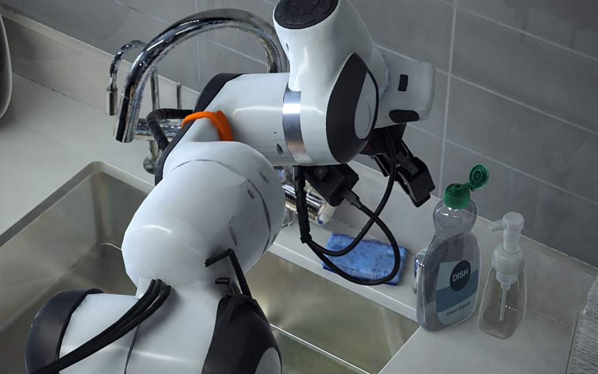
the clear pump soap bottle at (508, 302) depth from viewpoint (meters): 2.0
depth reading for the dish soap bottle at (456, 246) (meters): 2.0
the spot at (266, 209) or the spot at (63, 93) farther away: spot at (63, 93)
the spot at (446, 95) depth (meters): 2.0
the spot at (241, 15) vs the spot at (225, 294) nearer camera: spot at (225, 294)
